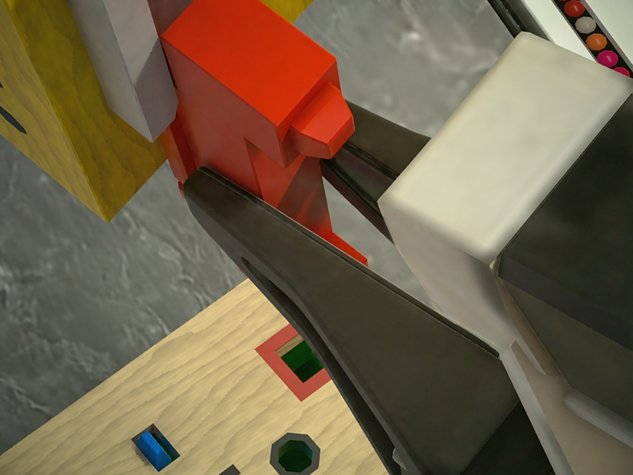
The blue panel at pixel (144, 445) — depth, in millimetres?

567

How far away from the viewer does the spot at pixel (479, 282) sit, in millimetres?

264

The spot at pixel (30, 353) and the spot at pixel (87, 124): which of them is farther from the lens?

spot at pixel (30, 353)

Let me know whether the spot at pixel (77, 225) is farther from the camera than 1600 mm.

No.

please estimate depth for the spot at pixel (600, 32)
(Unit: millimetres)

758

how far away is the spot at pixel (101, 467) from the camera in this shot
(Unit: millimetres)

568

